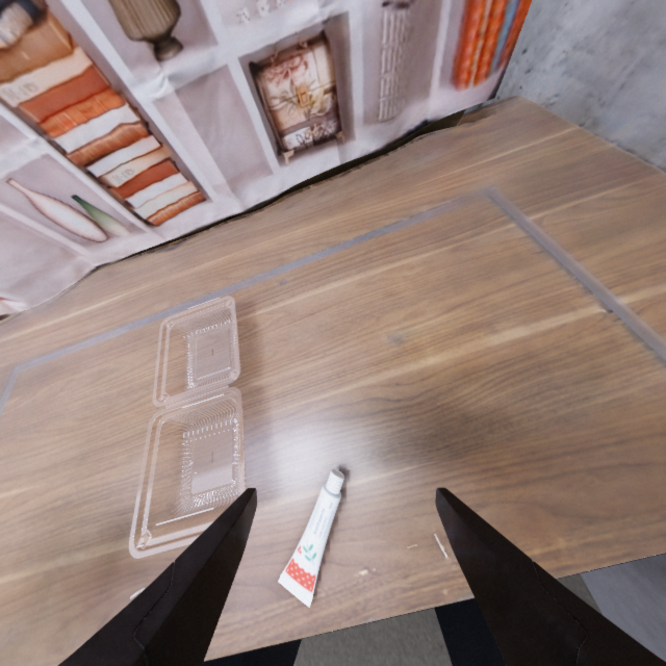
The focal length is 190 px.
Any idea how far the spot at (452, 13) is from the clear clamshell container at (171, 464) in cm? 82.2 cm
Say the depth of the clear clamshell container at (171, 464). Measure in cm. 26.6 cm
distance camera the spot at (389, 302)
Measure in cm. 31.5 cm
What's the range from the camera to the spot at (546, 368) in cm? 24.1 cm
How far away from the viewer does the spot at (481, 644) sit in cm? 27.3 cm
